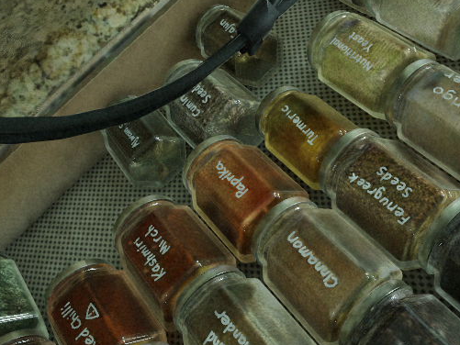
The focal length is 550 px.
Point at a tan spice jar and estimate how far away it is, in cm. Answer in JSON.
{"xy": [315, 272], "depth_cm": 37.9}
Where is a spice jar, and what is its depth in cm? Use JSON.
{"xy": [106, 316], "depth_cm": 42.1}
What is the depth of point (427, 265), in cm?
38.2
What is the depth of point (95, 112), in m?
0.207
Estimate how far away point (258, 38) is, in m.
0.227
